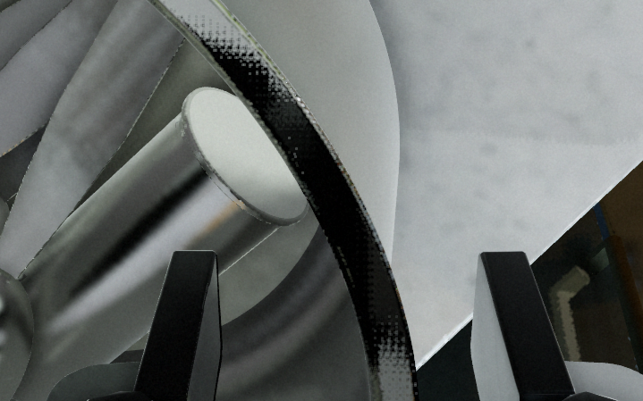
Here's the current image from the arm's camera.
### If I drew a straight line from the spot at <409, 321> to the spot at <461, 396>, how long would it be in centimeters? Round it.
23

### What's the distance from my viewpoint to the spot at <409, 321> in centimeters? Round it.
23

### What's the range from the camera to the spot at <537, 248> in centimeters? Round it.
22

